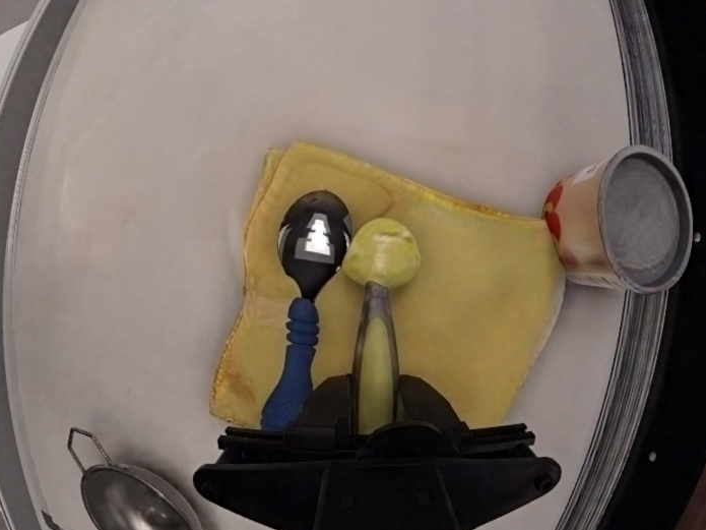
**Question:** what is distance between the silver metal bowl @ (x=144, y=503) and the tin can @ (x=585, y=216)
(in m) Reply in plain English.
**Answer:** Best guess: 0.319 metres.

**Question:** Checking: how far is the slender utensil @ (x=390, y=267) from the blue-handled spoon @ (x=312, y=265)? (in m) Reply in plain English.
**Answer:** That's roughly 0.037 metres.

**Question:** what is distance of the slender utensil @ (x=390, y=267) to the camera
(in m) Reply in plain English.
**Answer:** Close to 0.135 metres.

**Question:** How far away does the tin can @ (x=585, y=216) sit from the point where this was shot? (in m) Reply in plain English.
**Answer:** Approximately 0.126 metres.

